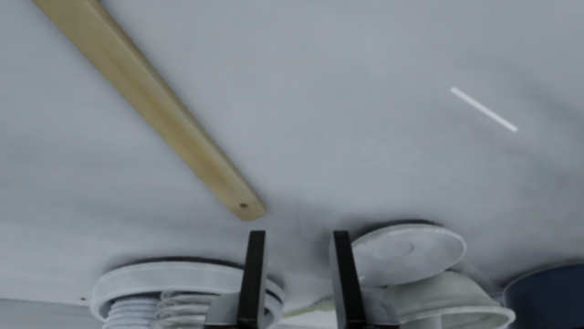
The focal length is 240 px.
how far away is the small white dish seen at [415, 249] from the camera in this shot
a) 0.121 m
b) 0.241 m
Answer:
b
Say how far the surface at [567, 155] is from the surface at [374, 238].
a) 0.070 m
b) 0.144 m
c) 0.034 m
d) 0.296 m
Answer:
b
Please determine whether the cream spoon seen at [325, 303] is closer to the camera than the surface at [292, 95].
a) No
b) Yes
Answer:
a
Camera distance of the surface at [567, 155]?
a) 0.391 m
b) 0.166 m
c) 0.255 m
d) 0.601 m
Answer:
b
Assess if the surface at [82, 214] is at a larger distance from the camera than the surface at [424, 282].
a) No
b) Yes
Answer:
a
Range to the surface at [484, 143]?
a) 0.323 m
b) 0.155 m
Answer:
b
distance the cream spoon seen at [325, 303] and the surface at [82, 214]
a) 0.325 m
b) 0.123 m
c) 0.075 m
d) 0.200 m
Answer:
a
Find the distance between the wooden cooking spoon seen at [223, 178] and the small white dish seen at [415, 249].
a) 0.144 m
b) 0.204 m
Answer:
b
